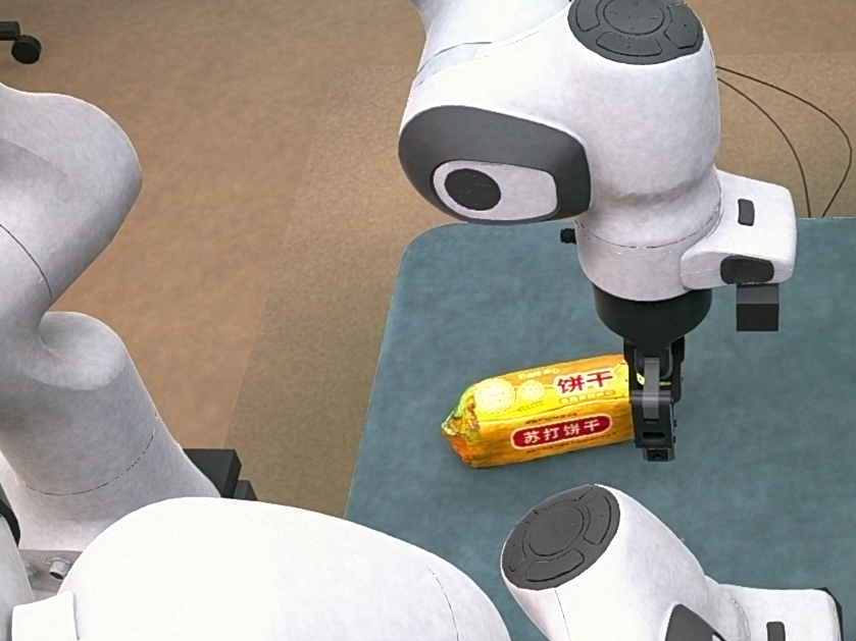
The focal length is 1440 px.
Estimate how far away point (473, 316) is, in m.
1.312
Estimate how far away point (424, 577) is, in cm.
49.5
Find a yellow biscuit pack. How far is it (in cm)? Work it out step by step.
Pixel: (586, 417)
Edge pixels: (529, 370), (546, 455)
Size in pixels = sqrt((546 - 529)^2 + (455 - 370)^2) = 87 px
Actual size ≈ 7.2 cm
Depth = focal length * actual size / size in pixels = 1440 * 7.2 / 87 = 119.2 cm
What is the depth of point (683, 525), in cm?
113.7
